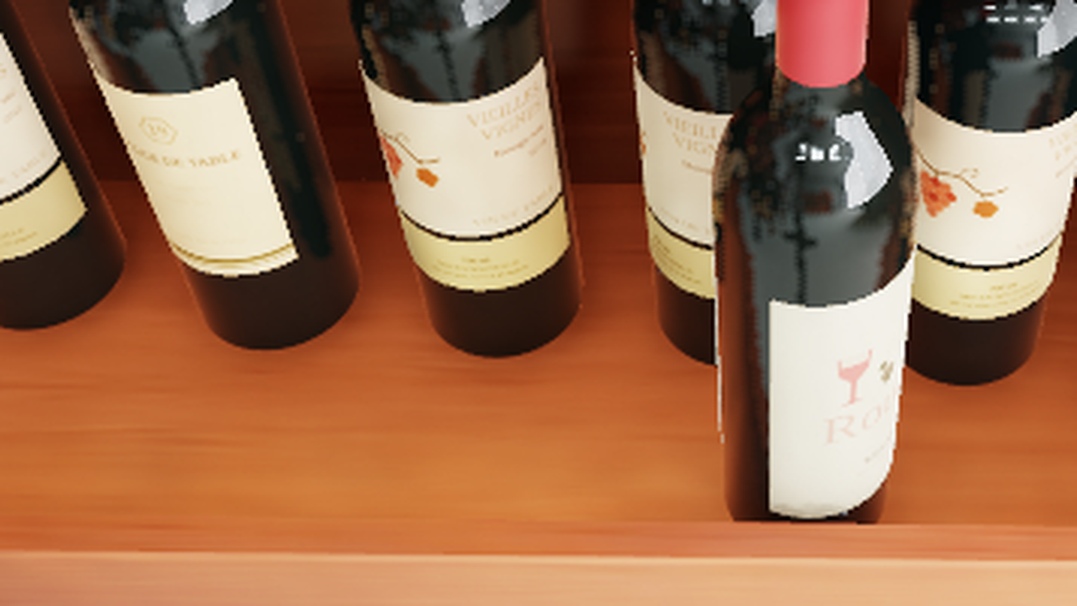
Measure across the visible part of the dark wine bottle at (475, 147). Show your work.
True size ~ 7.2 cm
Edges: (386, 160), (564, 135)
Apparent size = sqrt((564 - 386)**2 + (160 - 135)**2) = 180 px
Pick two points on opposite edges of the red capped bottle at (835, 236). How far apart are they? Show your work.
True size ~ 6.8 cm
Edges: (711, 236), (916, 236)
Apparent size = 916 - 711 = 205 px
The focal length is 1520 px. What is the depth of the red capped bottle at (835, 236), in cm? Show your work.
Depth = focal length * true size / apparent size = 1520 * 6.8 / 205 = 50.4 cm
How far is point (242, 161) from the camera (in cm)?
61.0
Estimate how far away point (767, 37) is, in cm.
54.9
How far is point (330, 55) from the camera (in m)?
0.707
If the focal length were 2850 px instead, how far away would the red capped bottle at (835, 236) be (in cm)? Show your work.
Depth = focal length * true size / apparent size = 2850 * 6.8 / 205 = 94.5 cm
